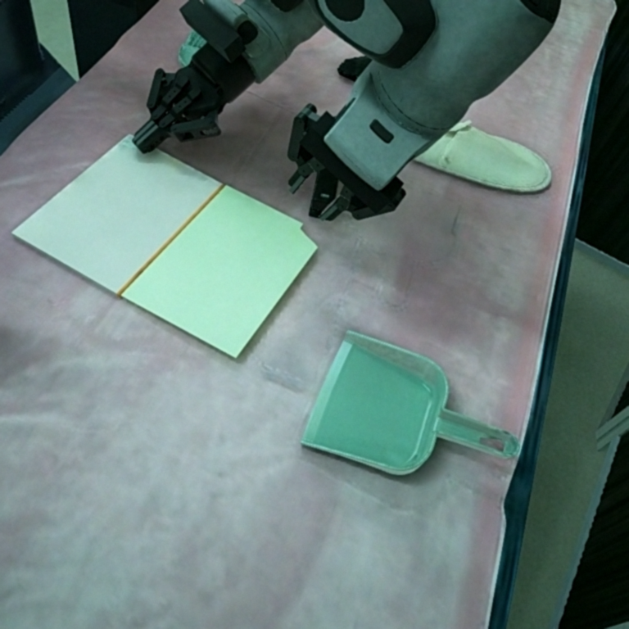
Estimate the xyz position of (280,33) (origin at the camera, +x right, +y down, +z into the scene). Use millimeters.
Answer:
(-43, -351, 814)

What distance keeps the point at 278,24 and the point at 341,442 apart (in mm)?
518

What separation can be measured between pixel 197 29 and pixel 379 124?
0.381 m

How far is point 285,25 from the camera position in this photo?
0.814 metres

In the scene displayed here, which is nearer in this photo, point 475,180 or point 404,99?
point 404,99

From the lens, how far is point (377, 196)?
552 millimetres

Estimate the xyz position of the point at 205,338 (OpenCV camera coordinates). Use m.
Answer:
(-0.117, 0.026, 0.700)

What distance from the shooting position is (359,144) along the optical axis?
1.699 ft

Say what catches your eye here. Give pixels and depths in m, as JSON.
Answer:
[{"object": "white slipper", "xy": [473, 164], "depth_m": 0.937}, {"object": "green dustpan", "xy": [401, 397], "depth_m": 0.710}, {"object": "thin booklet", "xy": [181, 269], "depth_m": 0.749}]

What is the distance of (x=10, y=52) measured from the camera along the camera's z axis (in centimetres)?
103.0

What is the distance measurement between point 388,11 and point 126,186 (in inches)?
18.35

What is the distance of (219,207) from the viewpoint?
31.98 inches

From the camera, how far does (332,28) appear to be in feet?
1.551

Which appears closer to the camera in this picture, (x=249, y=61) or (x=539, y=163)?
(x=249, y=61)

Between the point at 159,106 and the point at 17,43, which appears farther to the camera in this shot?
the point at 17,43

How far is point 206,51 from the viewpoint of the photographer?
81.1 centimetres

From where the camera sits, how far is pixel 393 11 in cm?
44.1

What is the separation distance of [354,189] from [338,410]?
0.806 feet
